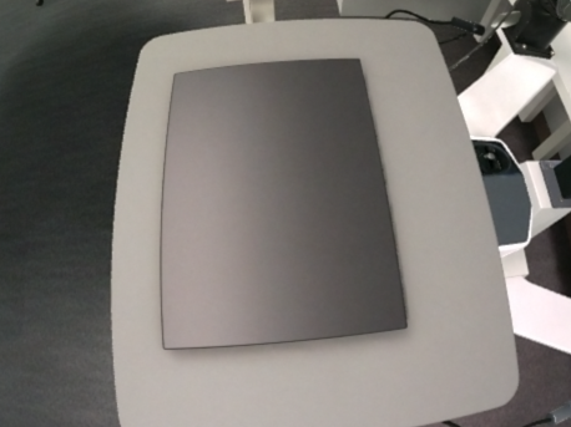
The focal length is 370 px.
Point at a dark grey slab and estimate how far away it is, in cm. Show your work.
Location: (293, 201)
Edges: (160, 212), (387, 193)
Size in pixels = sqrt((387 - 160)^2 + (212 - 193)^2) = 228 px
Actual size ≈ 22.9 cm
Distance from the camera = focal length * actual size / size in pixels = 370 * 22.9 / 228 = 37.2 cm
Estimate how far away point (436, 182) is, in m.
0.396
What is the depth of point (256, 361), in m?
0.333
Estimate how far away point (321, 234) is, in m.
0.351
